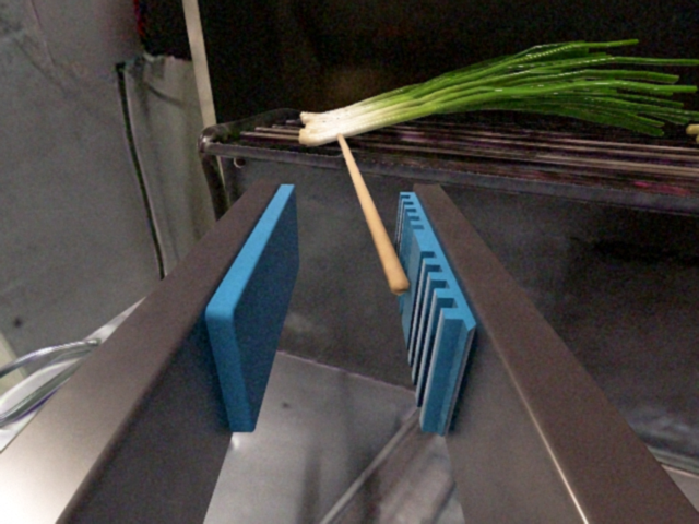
Comparing the point at <674, 24> and the green onion skewer @ <557, 86>, the more distant object is the point at <674, 24>.
The camera depth at the point at <501, 188> is 16.6cm.
Of the two, the point at <335, 371> and the point at <287, 479>, the one nearest the camera is the point at <287, 479>.
Measured from the camera, the point at <687, 290> is 17.9cm away.
The point at <674, 24> lies at a distance from the green onion skewer @ <557, 86> of about 53.5cm.
In this image, the depth of the point at <366, 429> is roughly 24.8cm.
The point at <642, 357> has a depth from the camera of 20.2cm.
